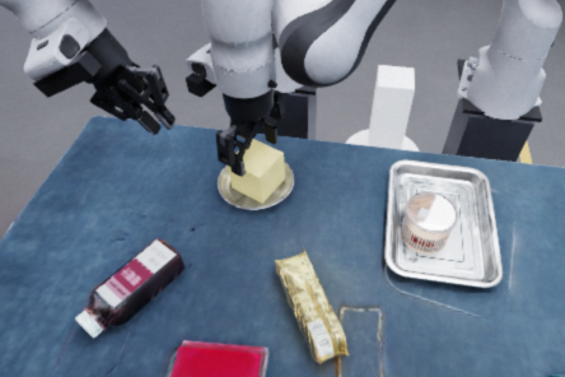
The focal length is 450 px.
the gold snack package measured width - 2.1 inches
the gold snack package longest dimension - 6.1 inches
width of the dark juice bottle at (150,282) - 2.5 inches
